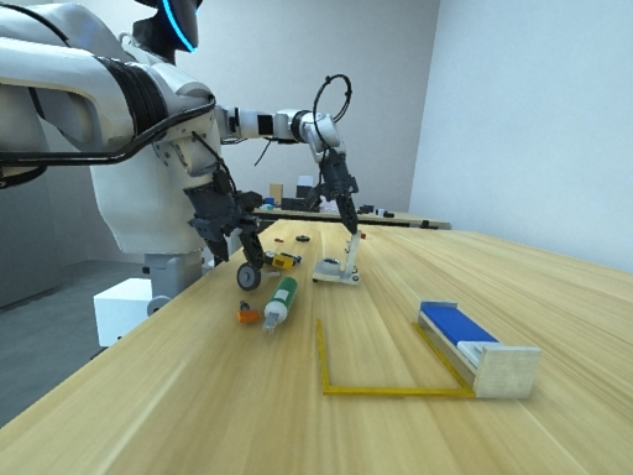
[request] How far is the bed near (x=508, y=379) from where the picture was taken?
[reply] 20.8 cm.
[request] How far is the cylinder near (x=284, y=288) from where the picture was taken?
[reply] 33.7 cm.
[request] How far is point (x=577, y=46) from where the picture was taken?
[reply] 89.2 cm.
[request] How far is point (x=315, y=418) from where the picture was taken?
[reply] 18.1 cm.
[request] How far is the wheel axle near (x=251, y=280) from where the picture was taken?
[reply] 37.7 cm.
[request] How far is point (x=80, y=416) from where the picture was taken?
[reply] 17.0 cm.
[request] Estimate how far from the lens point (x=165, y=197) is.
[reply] 33.3 cm.
